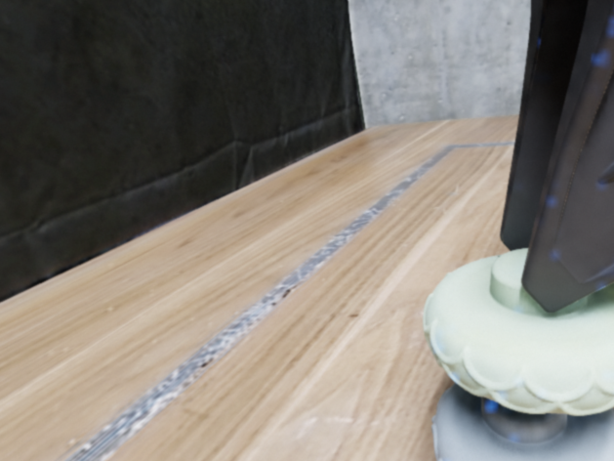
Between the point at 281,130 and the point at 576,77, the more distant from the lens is the point at 281,130.
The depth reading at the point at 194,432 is 222 mm.
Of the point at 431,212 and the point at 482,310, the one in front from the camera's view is the point at 482,310.
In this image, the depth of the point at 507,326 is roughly 110 mm.
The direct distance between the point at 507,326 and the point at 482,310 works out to 10 mm.
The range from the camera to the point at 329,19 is 813 mm.
